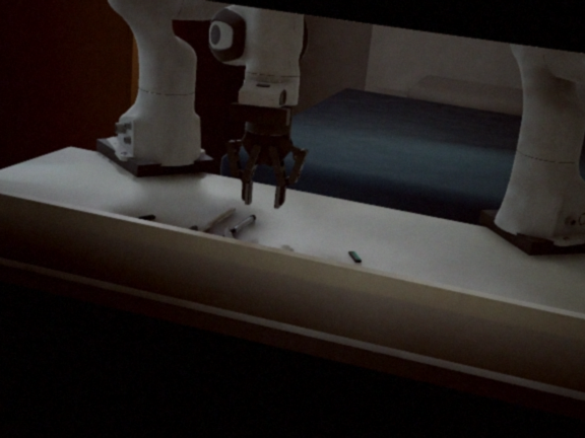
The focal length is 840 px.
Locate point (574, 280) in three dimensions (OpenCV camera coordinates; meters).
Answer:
(0.461, 0.101, 1.362)

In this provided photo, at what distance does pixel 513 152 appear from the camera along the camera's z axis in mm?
3048

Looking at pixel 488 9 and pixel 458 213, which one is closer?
pixel 488 9

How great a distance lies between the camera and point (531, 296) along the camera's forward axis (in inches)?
50.38

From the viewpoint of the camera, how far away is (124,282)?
117.4 cm

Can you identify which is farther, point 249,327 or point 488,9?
point 249,327

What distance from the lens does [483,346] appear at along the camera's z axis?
1033 millimetres

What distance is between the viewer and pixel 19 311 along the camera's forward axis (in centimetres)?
124.7

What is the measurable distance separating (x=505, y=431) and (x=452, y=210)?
147.7 centimetres

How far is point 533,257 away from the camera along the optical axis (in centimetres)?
144.9

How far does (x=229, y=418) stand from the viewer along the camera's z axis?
3.884 feet

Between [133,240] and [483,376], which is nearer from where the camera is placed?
[483,376]

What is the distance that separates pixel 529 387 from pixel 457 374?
0.287 feet

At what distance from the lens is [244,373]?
115.5 cm

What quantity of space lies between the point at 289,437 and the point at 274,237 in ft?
1.218

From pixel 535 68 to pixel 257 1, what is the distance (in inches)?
25.70

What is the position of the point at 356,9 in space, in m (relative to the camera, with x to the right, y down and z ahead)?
(0.073, -0.236, 0.946)

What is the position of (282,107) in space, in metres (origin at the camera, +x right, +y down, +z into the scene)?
(-0.015, -0.172, 1.309)

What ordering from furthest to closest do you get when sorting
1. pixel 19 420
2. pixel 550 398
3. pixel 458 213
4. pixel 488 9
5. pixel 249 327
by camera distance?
pixel 458 213 > pixel 19 420 > pixel 249 327 > pixel 550 398 > pixel 488 9

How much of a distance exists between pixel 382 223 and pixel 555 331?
1.889 feet

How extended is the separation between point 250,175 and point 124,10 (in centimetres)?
43.2

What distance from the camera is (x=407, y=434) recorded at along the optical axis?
3.613 ft

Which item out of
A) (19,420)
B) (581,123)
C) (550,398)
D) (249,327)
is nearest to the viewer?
(550,398)
